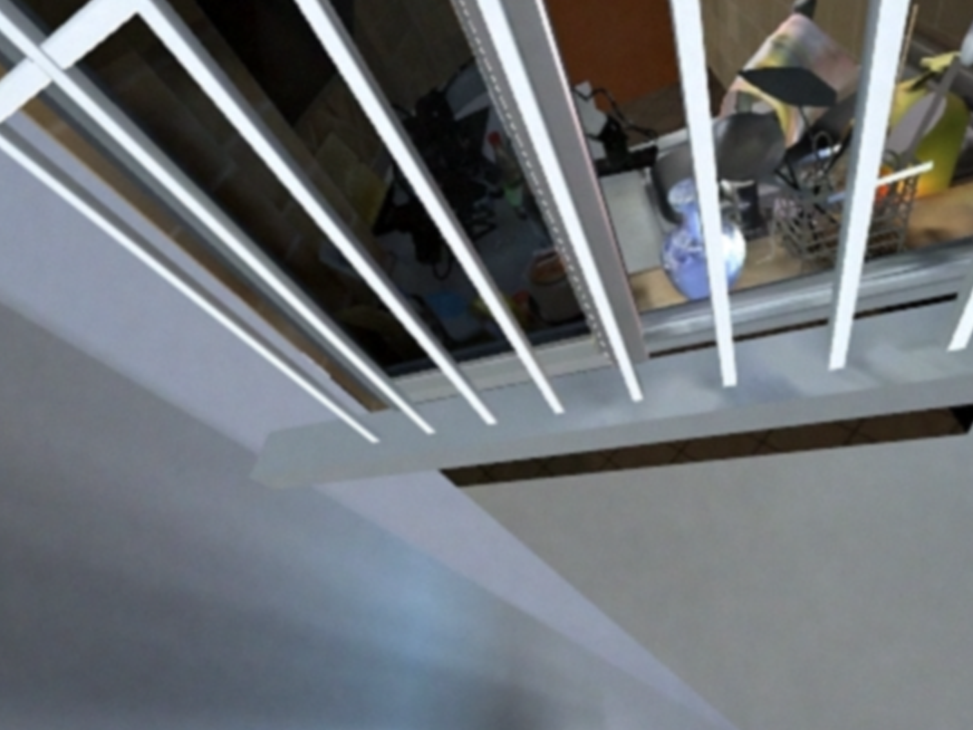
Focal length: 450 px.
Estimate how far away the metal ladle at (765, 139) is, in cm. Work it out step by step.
Actual size ≈ 7.3 cm
Endpoints: (756, 180), (770, 118)
Apparent size = √((770 − 756)² + (180 − 118)²) = 64 px
Depth = focal length × actual size / apparent size = 450 × 7.3 / 64 = 51.3 cm
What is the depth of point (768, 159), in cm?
53.9
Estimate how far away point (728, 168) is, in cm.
56.5
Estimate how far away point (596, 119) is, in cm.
112.4
